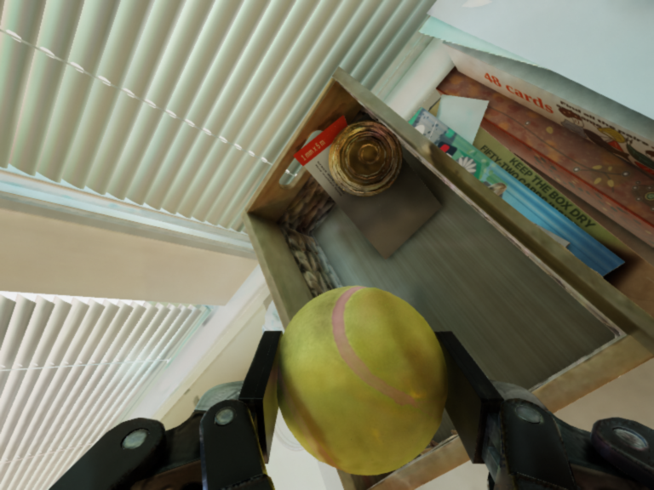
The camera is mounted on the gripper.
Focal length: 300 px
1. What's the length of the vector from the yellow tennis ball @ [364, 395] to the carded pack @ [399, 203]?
The distance is about 9.9 inches.
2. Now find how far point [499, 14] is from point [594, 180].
Approximately 6.3 inches.
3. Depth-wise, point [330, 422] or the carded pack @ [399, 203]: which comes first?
Point [330, 422] is closest.
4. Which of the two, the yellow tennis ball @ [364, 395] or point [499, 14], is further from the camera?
That's point [499, 14].
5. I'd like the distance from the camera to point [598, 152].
It's roughly 9.4 inches from the lens.
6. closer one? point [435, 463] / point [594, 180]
Closer: point [435, 463]
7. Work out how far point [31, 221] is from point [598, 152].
~21.0 inches
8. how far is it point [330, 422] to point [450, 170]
They're about 6.3 inches apart.
